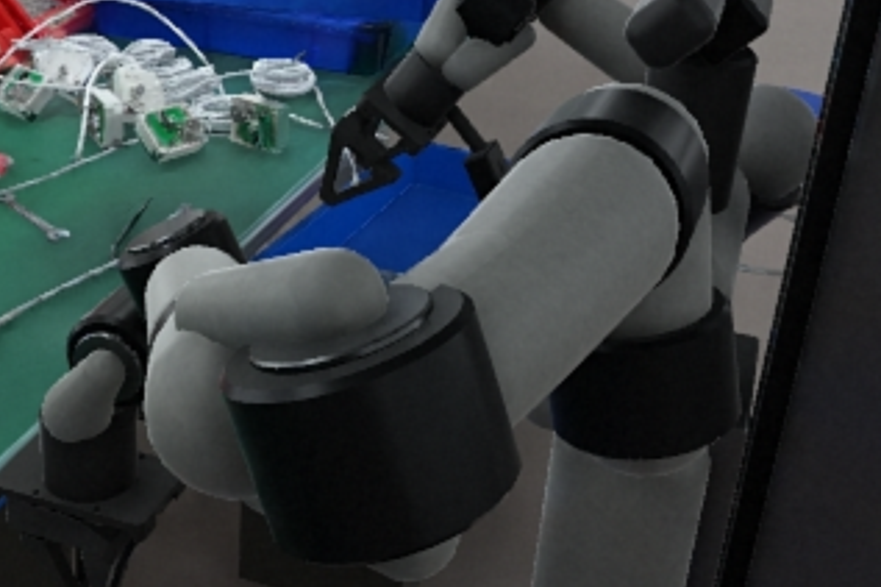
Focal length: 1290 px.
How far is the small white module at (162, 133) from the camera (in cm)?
136.8
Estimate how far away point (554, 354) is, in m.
0.45
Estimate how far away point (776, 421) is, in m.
0.76
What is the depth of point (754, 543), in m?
0.80
